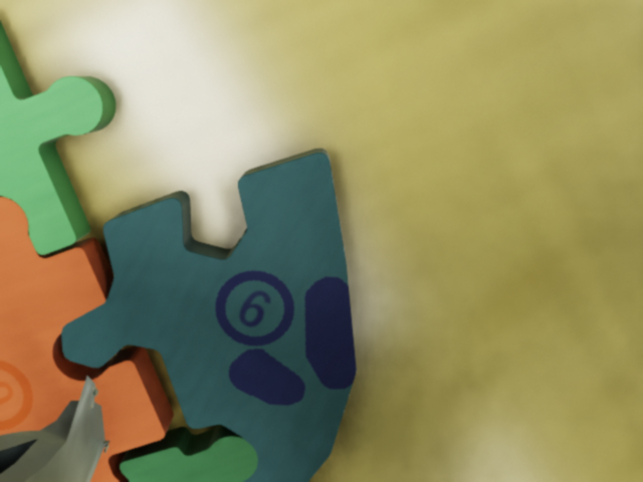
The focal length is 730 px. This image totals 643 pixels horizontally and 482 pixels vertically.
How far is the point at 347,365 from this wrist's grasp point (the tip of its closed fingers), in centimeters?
2.6

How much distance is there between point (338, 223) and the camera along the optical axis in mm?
94

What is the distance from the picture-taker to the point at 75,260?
95 mm

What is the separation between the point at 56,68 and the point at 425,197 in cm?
5.1

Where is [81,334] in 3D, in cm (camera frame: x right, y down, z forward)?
(-3.2, 1.2, 9.7)

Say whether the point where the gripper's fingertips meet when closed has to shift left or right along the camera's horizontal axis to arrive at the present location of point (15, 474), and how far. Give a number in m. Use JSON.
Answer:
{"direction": "left", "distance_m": 0.030}

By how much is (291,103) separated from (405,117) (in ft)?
0.050

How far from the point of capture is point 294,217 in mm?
93

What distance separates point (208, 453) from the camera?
0.330 feet

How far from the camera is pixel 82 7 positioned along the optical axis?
94mm

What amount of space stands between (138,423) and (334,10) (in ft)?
0.199

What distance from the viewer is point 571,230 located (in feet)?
0.329

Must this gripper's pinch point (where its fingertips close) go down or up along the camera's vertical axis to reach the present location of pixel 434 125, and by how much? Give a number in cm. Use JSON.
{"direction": "up", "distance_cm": 2.6}

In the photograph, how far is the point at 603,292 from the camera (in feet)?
0.335

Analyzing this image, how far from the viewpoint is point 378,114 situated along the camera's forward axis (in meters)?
0.097

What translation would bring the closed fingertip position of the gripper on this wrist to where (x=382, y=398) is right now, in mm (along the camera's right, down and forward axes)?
(2, 12, 33)

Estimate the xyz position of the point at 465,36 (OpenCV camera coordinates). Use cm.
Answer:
(1.9, -2.6, 9.5)

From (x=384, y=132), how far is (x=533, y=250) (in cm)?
2.6

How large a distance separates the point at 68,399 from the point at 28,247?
0.021 metres

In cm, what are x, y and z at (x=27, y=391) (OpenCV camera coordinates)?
(-4.0, 2.0, 9.9)

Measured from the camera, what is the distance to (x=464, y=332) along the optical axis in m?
0.103

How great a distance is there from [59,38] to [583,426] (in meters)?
0.090
